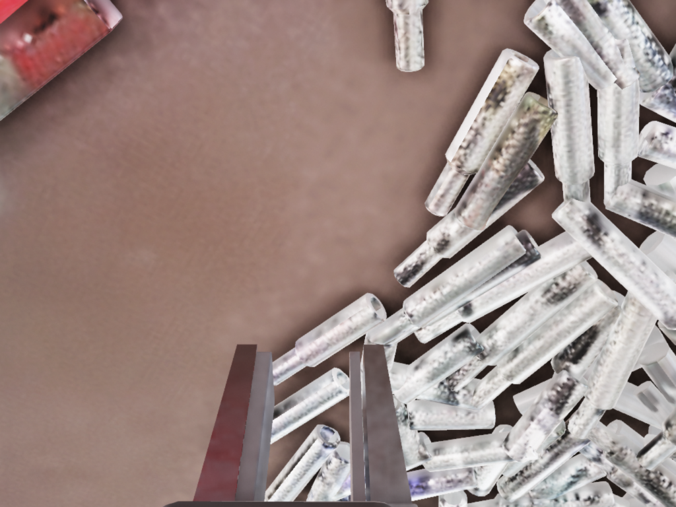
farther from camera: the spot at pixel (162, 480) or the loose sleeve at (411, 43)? The spot at pixel (162, 480).
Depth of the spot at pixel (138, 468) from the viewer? 9.4 inches.
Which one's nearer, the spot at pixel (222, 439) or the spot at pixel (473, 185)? The spot at pixel (222, 439).
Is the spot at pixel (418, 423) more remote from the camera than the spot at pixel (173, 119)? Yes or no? Yes.
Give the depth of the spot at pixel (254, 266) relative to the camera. 7.7 inches.
